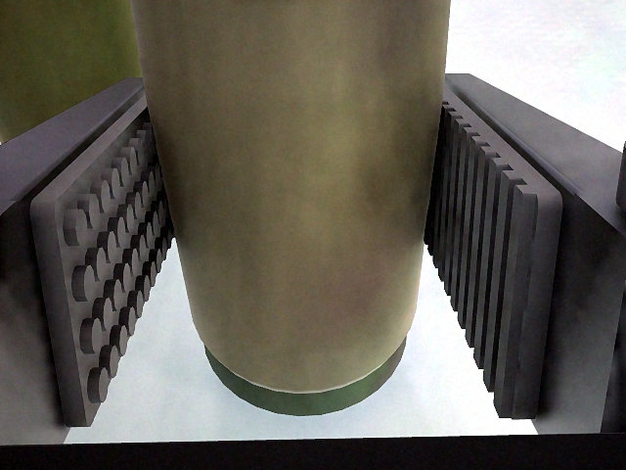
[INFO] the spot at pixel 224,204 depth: 0.084 m
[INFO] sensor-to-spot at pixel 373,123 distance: 0.076 m
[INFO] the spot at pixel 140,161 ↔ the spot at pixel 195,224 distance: 0.013 m
